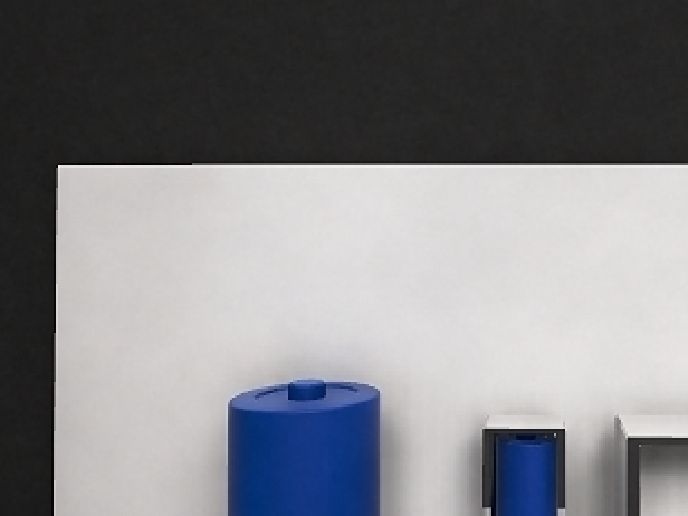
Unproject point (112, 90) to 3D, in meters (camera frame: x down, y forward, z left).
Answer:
(-0.045, 0.192, 0.056)

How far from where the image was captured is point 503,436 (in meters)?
0.146

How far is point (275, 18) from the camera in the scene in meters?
0.179

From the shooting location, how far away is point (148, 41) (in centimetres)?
18.9

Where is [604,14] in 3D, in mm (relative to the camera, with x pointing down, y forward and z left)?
(-64, 153, -68)

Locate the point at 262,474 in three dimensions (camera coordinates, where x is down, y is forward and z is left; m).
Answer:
(0.043, 0.137, 0.014)

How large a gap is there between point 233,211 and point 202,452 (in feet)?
0.201

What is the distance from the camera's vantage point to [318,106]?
17.5cm

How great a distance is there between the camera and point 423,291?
160 millimetres

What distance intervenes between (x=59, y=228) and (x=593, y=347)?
5.46 inches

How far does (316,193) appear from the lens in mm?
168

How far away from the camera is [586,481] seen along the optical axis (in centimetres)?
14.8

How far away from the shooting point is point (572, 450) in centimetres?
14.9

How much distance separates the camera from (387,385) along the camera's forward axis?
0.163 m

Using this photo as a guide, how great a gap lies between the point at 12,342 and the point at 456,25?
0.144 metres
